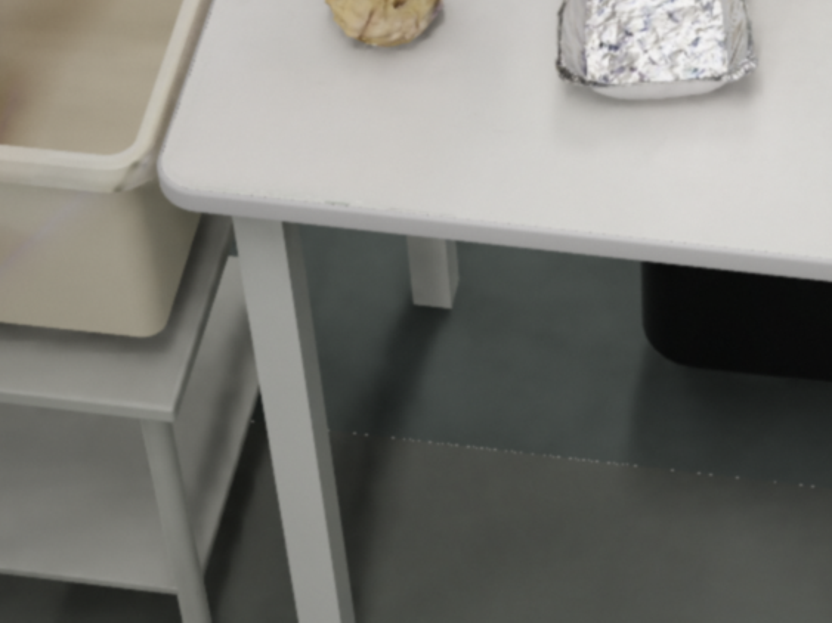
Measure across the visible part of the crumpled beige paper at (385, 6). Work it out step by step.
Actual size ≈ 8.9 cm
Endpoints: (331, 10), (443, 2)
Size in pixels = √((443 − 331)² + (10 − 2)²) = 112 px
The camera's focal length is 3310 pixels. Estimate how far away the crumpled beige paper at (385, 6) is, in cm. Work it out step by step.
Distance from the camera = focal length × actual size ÷ size in pixels = 3310 × 8.9 ÷ 112 = 263.0 cm
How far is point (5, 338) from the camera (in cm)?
284.3
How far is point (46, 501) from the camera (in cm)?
309.7
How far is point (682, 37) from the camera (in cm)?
263.4
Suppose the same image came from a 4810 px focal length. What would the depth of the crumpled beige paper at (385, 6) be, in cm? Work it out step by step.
Distance from the camera = focal length × actual size ÷ size in pixels = 4810 × 8.9 ÷ 112 = 382.2 cm
